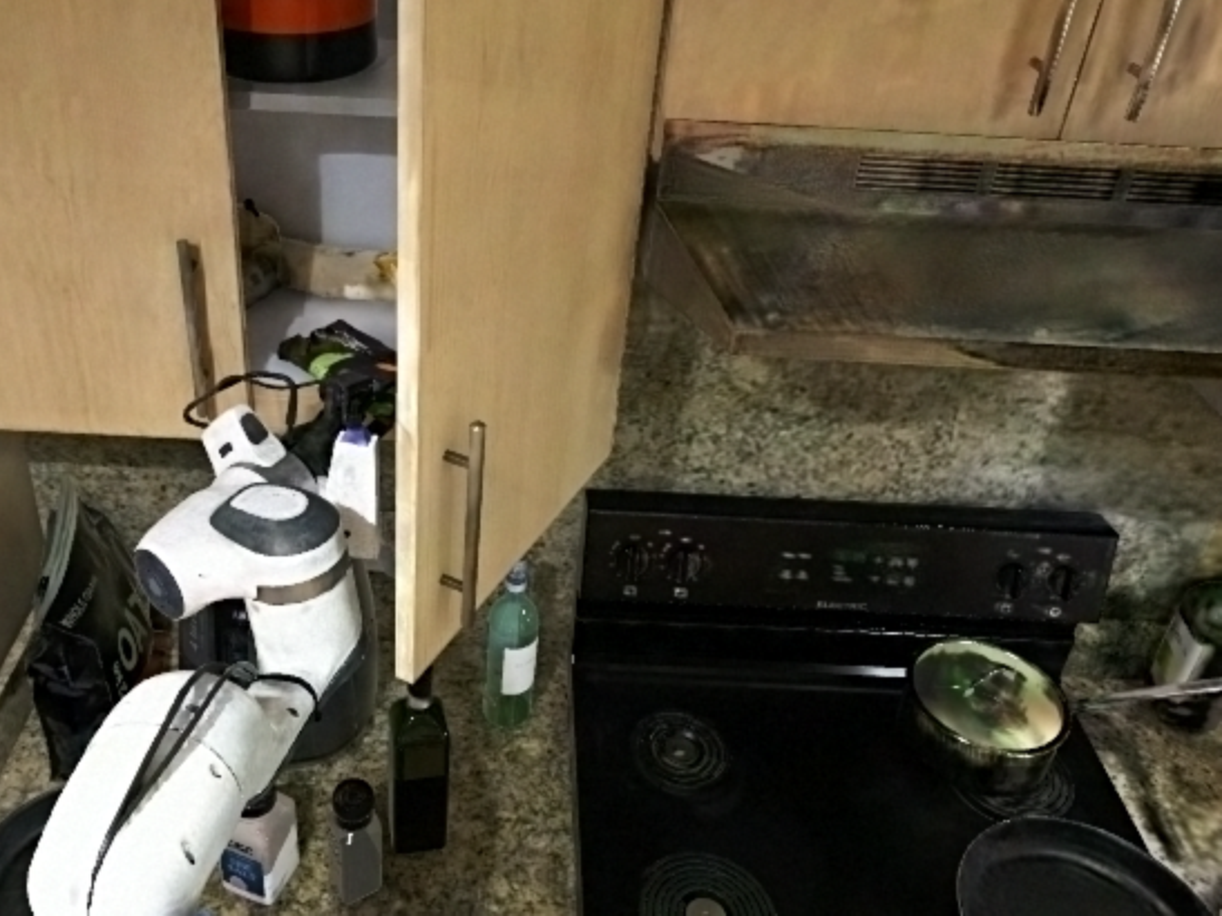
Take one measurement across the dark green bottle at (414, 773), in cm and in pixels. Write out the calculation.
True span ≈ 7.9 cm
Opposite edges: (386, 773), (448, 773)
Apparent span = 448 - 386 = 62 px
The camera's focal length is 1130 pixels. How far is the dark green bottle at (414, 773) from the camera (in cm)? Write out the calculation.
Depth = focal length × true span / apparent span = 1130 × 7.9 / 62 = 144.0 cm
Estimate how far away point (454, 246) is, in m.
0.800
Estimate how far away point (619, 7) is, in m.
0.934
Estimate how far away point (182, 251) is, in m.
1.108
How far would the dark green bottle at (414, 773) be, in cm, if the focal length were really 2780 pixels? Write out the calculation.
Depth = focal length × true span / apparent span = 2780 × 7.9 / 62 = 354.2 cm
